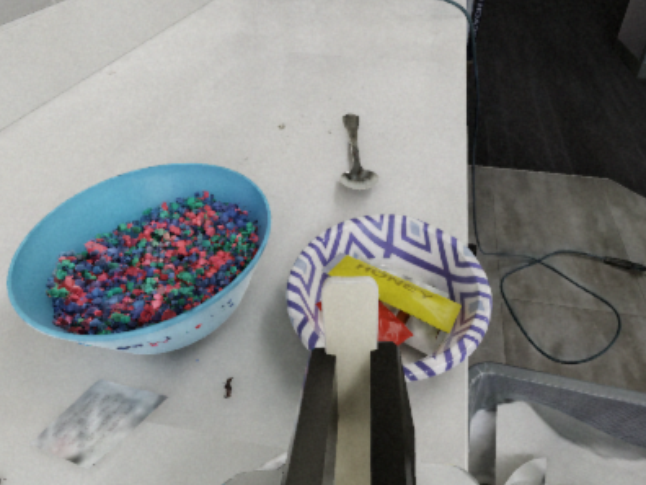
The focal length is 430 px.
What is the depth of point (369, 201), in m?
0.448
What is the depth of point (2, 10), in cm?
55.4
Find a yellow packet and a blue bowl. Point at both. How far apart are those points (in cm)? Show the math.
Yellow packet: at (407, 293), depth ≈ 32.2 cm
Blue bowl: at (100, 218), depth ≈ 36.2 cm
Offset in the image plane ≈ 25.9 cm
Depth offset = 36.2 - 32.2 = 4.0 cm
Distance = √(offset in the image plane² + depth offset²) = √(25.9² + 4.0²) = 26.2 cm
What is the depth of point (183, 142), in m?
0.533
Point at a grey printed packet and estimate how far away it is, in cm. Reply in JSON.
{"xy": [103, 413], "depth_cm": 27.7}
